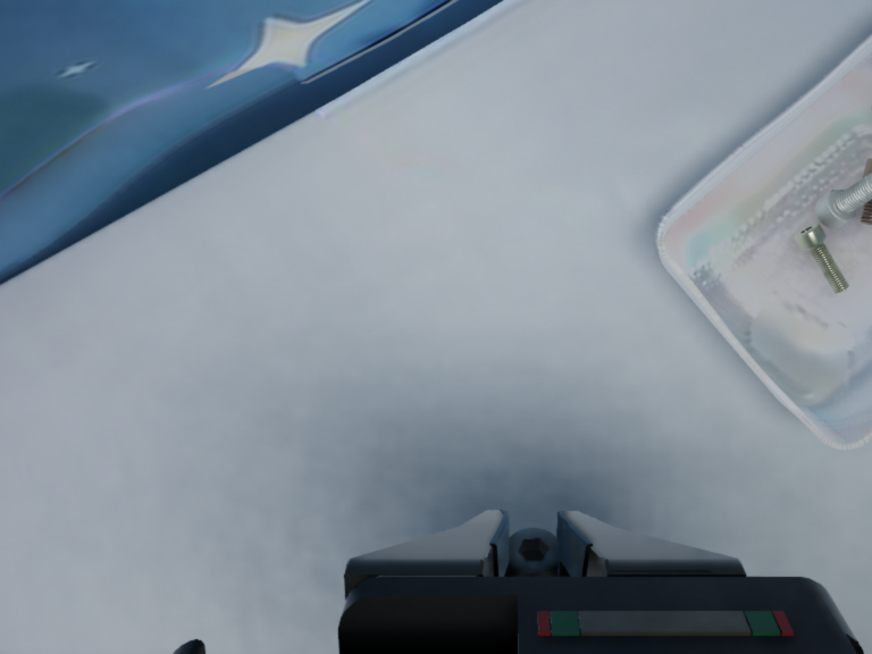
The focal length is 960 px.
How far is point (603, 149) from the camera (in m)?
0.364
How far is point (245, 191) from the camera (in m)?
0.364
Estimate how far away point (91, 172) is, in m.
0.339
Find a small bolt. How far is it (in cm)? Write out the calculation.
Pixel: (839, 284)
Edges: (805, 227), (843, 291)
Span in the image = √((843 − 805)² + (291 − 227)²) = 74 px
True span ≈ 2.8 cm
Depth = focal length × true span / span in the image = 960 × 2.8 / 74 = 36.3 cm
